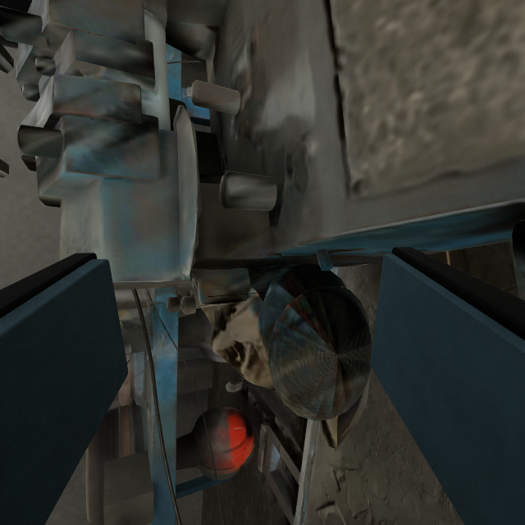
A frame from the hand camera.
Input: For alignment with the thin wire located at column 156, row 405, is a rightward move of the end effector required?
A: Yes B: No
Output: B
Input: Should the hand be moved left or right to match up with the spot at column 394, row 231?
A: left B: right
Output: B
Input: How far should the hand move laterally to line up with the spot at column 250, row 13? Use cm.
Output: right: 0.4 centimetres
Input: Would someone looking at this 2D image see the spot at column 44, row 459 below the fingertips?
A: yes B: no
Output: A
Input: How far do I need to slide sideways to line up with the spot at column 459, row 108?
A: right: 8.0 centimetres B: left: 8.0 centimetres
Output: A
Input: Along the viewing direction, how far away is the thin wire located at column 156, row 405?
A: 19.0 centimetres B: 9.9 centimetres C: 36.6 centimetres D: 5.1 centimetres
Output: C
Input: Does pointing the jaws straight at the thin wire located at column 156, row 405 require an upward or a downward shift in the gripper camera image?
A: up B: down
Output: B
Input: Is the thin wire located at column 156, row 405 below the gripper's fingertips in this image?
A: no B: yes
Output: B
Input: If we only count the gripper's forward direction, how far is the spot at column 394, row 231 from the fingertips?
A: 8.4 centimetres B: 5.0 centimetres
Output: A
